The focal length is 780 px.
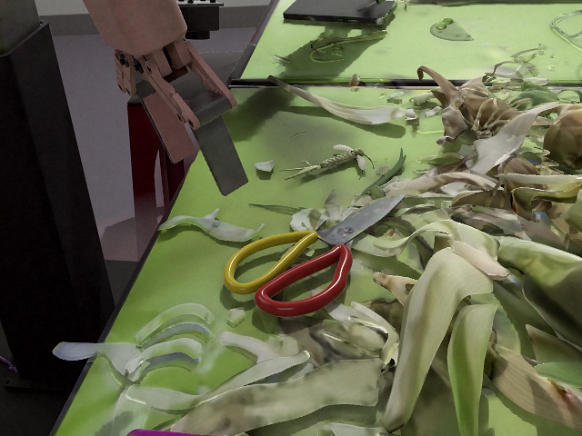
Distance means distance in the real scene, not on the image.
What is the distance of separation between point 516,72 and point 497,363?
1.762 ft

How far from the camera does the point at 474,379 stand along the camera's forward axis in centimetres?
49.1

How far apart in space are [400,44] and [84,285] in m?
0.605

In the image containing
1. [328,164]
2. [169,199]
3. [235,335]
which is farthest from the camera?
[169,199]

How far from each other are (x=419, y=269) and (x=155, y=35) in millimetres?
327

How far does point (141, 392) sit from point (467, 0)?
929 mm

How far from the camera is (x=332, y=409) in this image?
1.830 ft

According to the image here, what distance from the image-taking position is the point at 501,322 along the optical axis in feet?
2.043

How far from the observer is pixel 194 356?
23.68 inches

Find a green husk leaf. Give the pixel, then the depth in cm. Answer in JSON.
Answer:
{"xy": [425, 308], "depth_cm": 55.9}

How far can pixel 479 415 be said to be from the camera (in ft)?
1.786

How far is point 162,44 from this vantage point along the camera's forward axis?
480mm

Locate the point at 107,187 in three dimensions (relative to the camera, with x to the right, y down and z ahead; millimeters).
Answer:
(-585, -97, 2499)

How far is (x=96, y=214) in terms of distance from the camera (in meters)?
2.365

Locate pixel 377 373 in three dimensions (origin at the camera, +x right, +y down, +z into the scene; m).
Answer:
(0.063, 0.114, 0.572)

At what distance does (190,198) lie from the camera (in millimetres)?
812

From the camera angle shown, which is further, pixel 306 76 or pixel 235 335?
pixel 306 76

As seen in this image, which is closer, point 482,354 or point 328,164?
point 482,354
